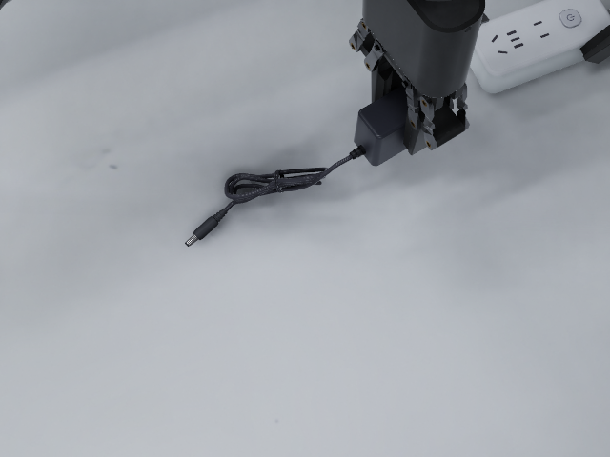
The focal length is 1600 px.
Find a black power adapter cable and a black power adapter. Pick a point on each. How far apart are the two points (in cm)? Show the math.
Black power adapter cable: pixel (280, 184), depth ≈ 124.8 cm
Black power adapter: pixel (382, 122), depth ≈ 119.4 cm
Gap in the image plane ≈ 8.9 cm
Depth gap = 124.8 − 119.4 = 5.4 cm
Distance = √(gap in the image plane² + depth gap²) = √(8.9² + 5.4²) = 10.4 cm
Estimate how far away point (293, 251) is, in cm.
125.9
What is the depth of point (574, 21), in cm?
131.3
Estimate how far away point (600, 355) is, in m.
1.232
